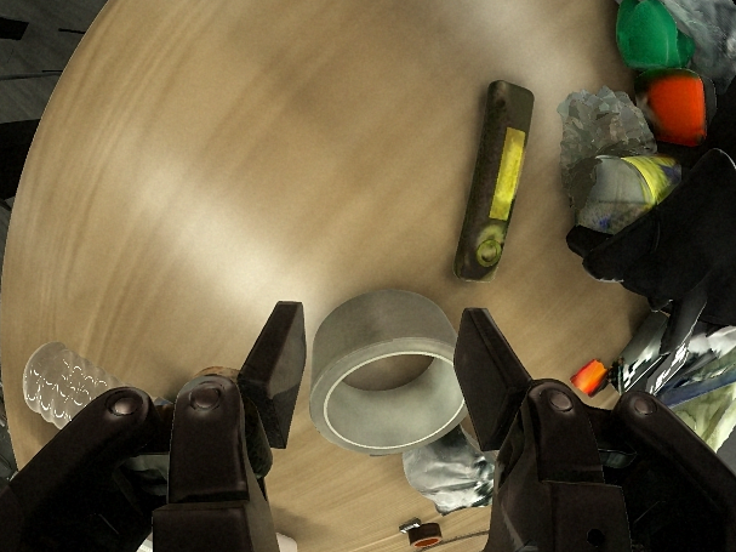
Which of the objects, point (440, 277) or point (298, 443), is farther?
point (298, 443)

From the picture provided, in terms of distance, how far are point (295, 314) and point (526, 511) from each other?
0.066 meters

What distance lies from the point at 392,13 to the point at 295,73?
0.057 m

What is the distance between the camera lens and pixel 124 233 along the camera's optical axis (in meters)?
0.147

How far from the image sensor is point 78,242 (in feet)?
0.471

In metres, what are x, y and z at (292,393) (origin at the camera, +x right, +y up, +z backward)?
(-0.019, -0.030, -0.075)

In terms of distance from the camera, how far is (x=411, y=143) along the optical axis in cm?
14.9

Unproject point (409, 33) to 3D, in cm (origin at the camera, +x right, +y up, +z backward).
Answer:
(2.1, 11.9, -12.4)

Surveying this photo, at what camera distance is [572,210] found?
6.80 inches

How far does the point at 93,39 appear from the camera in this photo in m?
0.096

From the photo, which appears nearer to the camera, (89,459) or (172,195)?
(89,459)

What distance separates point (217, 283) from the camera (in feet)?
0.549

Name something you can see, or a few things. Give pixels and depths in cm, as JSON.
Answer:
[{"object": "dark flat bar", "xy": [488, 192], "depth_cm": 15.0}, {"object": "grey duct tape roll", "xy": [343, 343], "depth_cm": 14.6}, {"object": "crumpled wrapper", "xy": [622, 132], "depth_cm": 12.6}]

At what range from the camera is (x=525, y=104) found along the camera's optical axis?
13.2 centimetres

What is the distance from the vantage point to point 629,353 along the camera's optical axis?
0.747 feet

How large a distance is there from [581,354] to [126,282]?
13.77 inches

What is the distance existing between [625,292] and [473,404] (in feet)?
0.766

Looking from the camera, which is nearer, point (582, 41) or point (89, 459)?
point (89, 459)
